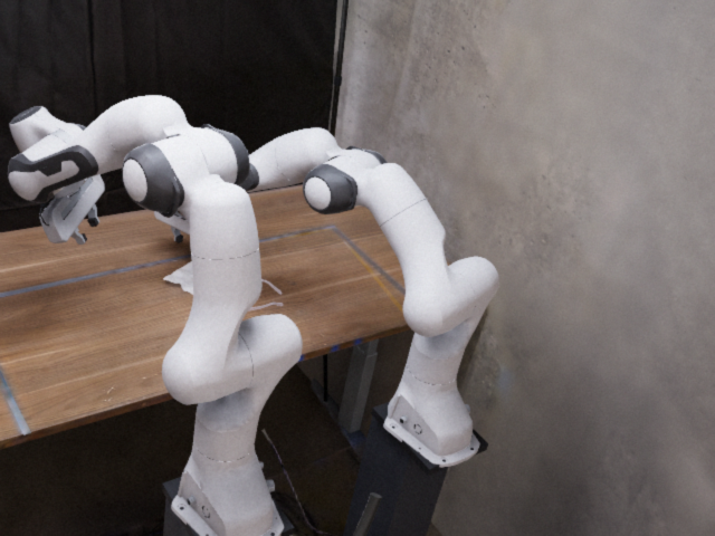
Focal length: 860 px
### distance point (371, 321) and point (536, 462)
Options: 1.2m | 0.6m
0.6m

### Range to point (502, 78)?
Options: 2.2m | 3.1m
2.2m

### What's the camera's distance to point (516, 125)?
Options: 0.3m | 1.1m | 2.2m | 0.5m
2.2m

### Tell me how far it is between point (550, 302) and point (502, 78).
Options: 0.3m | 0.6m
0.6m

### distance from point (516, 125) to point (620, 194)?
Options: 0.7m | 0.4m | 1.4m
0.4m

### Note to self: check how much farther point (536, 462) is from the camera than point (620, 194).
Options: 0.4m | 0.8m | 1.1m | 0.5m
0.4m

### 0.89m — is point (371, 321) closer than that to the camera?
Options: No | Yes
No

